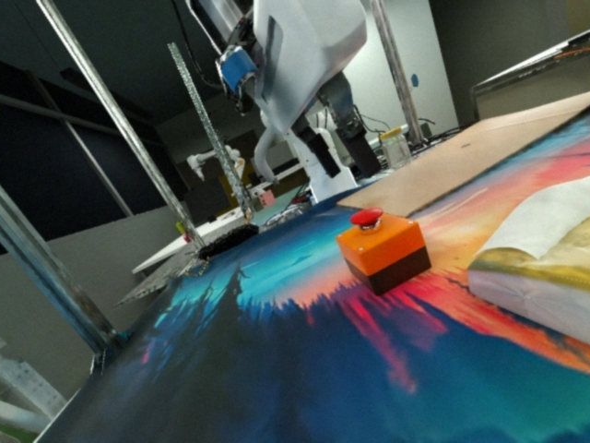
camera range to the orange button box at <385, 261>	233 mm
camera distance the clear container at <399, 147> minus the brown cardboard sheet at <516, 134>	210 mm
d(the brown cardboard sheet at <516, 134>, the orange button box at <385, 261>)	531 mm
pixel <553, 171> z-depth	320 mm
measured depth of pixel <277, 425>	165 mm
